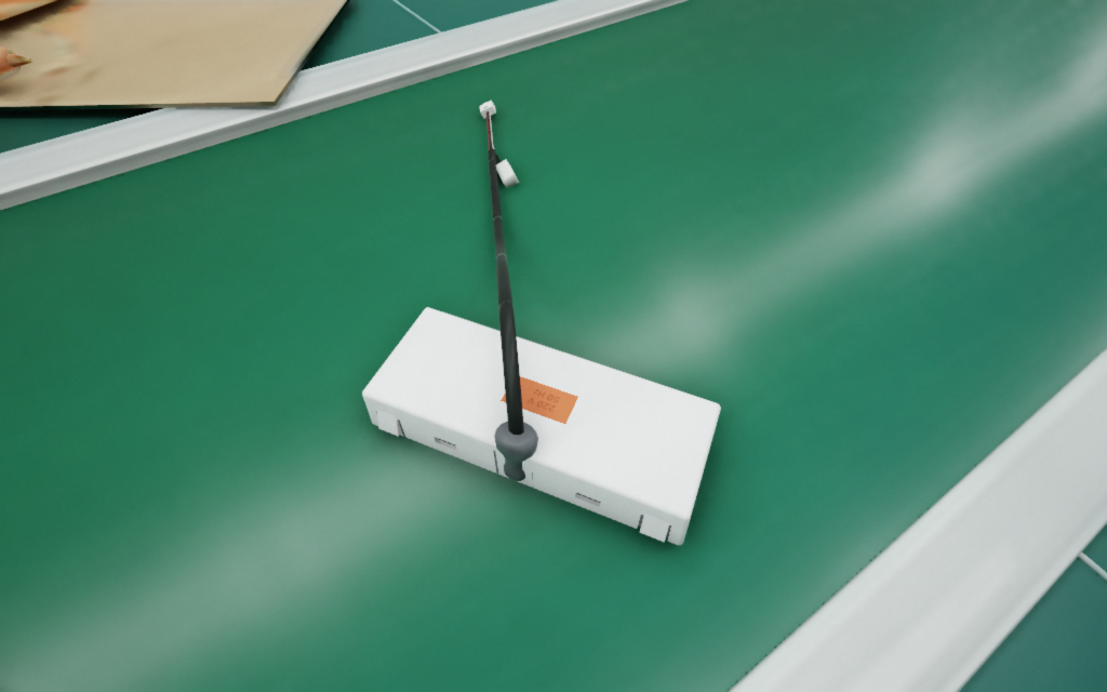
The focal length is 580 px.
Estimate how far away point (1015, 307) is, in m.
0.286
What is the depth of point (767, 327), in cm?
27.7
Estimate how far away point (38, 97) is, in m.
0.385
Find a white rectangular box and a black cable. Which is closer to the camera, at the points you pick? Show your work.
White rectangular box: pixel (422, 383), depth ≈ 22.6 cm
Black cable: pixel (506, 342), depth ≈ 19.9 cm
Depths: 19.9 < 22.6
Closer to the camera: black cable
